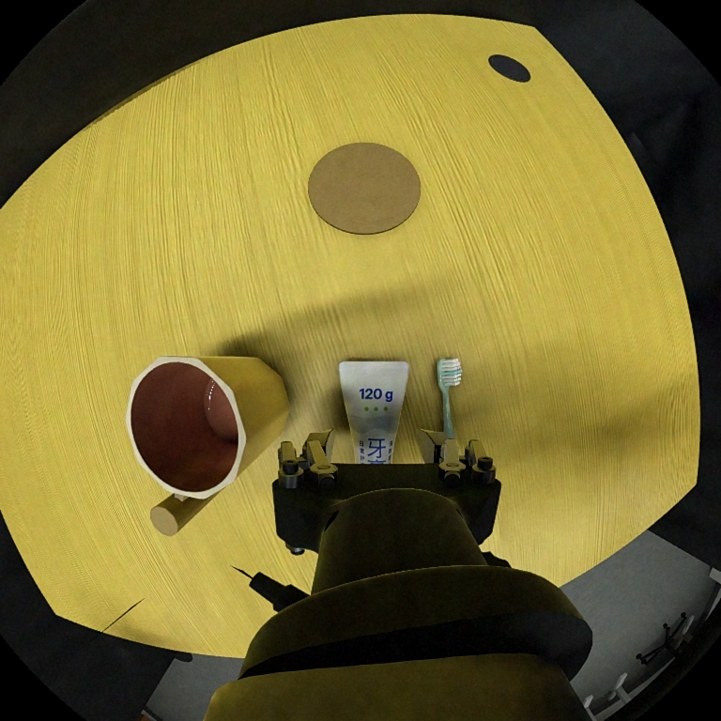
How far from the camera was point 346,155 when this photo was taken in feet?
0.81

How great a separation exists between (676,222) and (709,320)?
0.27 m

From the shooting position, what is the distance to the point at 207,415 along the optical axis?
0.24 m

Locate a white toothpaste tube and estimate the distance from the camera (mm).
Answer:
[378, 416], 219 mm

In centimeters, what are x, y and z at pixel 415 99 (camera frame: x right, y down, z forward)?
(5.9, -28.0, 24.9)

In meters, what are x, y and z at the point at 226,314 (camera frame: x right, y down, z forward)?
(-0.115, -0.040, 0.250)

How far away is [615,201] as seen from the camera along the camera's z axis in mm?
250

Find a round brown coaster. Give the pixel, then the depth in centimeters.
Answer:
[358, 188], 24.6 centimeters

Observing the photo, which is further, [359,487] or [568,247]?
[568,247]

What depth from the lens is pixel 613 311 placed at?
0.821 feet

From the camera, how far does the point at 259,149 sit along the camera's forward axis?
24.9cm

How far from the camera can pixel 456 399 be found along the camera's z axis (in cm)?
25.1

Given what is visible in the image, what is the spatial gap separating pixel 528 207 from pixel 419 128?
0.13 metres

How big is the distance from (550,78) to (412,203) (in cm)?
33.9

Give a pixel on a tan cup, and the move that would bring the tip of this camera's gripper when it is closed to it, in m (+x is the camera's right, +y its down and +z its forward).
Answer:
(172,439), offset (-0.142, 0.001, -0.045)

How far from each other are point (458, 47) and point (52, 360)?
0.66 m

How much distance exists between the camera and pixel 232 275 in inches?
9.83

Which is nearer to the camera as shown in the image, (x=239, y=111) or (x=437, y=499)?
(x=437, y=499)

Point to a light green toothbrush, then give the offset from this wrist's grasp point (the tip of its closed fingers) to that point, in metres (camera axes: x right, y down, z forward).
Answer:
(449, 372), offset (0.057, -0.045, 0.004)

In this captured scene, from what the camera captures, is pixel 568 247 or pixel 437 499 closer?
pixel 437 499

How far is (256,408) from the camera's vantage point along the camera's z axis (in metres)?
0.17
